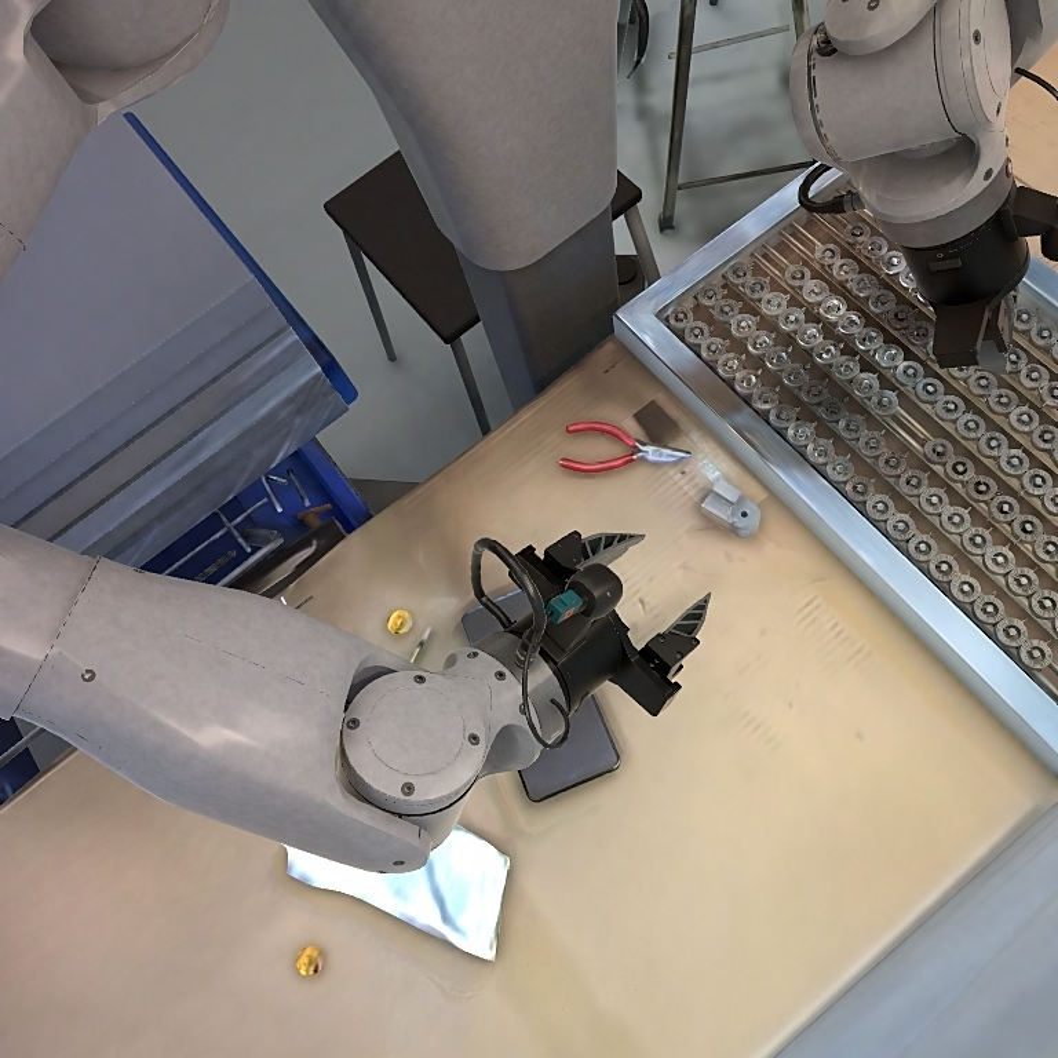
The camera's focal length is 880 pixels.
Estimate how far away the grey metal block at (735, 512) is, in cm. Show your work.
Real size ≈ 4.7 cm
Opposite edges: (708, 495), (757, 526)
Size in pixels = √((757 − 708)² + (526 − 495)²) = 58 px
Depth = focal length × real size ÷ size in pixels = 880 × 4.7 ÷ 58 = 71.3 cm
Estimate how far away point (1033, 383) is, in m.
0.71
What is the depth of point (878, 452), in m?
0.71
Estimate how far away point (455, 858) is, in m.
0.66
